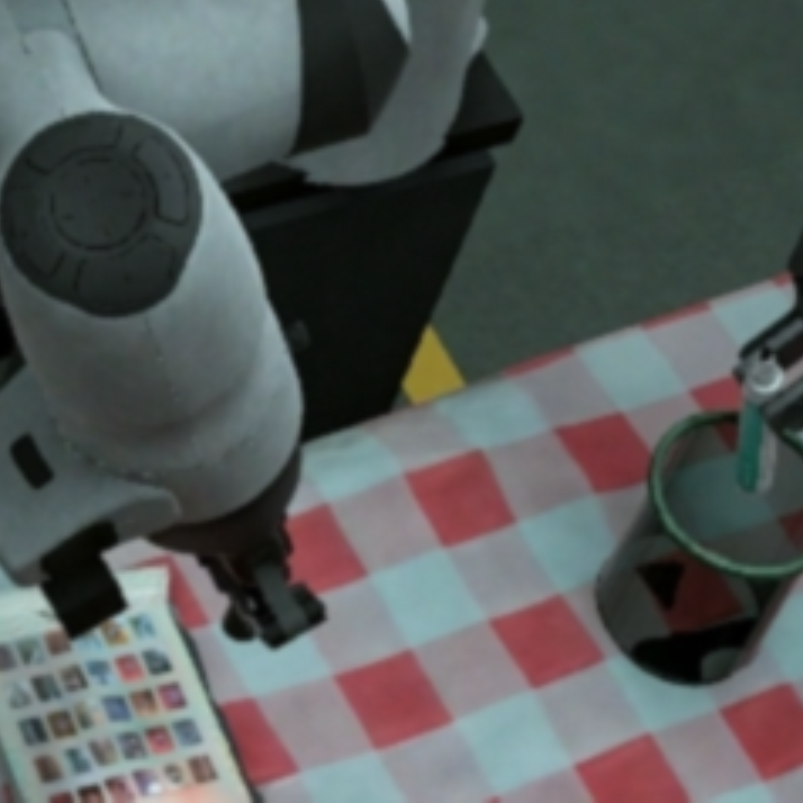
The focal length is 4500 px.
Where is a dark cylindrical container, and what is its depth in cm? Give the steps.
Pixel: (673, 592)
Edges: (634, 514), (796, 586)
Apparent span = sqrt((796 - 634)^2 + (586 - 514)^2) = 177 px
Real span: about 7.9 cm
Distance from the camera = focal length * real span / apparent span = 4500 * 7.9 / 177 = 200.8 cm
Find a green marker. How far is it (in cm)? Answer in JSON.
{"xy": [760, 470], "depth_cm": 195.2}
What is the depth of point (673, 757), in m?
2.007
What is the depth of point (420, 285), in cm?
226.2
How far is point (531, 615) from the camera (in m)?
2.037
